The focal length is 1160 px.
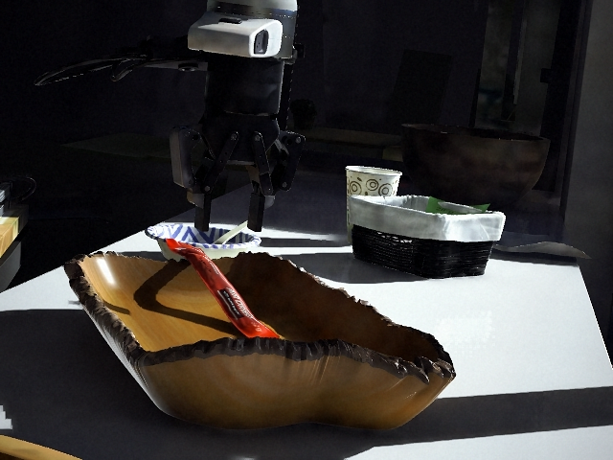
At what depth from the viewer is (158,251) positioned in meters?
1.573

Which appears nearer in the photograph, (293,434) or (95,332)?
(293,434)

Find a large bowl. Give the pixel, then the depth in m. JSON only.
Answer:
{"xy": [504, 178], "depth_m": 2.311}

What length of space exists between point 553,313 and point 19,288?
0.632 m

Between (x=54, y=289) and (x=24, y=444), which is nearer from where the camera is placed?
(x=24, y=444)

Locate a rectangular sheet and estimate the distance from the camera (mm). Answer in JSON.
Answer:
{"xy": [556, 247], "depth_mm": 1803}

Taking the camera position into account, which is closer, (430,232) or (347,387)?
(347,387)

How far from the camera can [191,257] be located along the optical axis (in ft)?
4.005

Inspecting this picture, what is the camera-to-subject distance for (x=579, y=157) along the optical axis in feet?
7.800

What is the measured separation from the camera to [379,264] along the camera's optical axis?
1.622m

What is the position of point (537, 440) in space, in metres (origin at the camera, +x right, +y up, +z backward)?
(0.184, -0.167, -0.921)

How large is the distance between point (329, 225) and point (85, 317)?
0.829 metres

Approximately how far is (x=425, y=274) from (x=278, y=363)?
2.468 feet

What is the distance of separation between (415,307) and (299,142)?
298mm

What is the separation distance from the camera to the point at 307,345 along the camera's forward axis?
0.851 meters

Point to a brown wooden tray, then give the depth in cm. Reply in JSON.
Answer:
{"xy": [265, 381], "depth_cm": 83.8}

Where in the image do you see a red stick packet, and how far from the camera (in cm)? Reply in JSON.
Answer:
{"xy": [239, 310], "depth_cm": 113.1}

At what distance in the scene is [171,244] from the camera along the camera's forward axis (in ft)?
4.162

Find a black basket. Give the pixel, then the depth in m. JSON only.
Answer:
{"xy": [388, 241], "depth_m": 1.599}

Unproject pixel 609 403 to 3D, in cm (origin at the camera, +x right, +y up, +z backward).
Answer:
(27.3, -15.7, -104.4)

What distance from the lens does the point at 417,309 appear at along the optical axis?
1365 millimetres

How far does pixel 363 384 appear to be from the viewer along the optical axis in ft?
2.859
